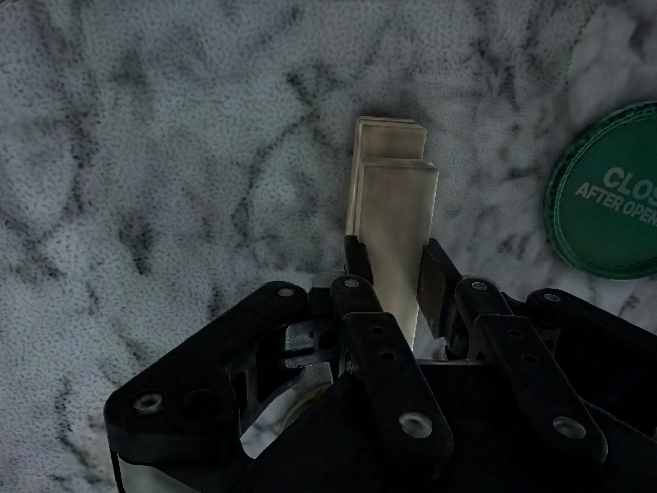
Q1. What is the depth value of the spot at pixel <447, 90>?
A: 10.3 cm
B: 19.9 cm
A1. B: 19.9 cm

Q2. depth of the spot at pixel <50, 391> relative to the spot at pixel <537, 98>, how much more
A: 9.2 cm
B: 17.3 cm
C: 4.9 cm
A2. C: 4.9 cm

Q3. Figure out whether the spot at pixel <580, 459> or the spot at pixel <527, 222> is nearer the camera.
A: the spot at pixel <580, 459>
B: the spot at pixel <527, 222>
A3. A: the spot at pixel <580, 459>

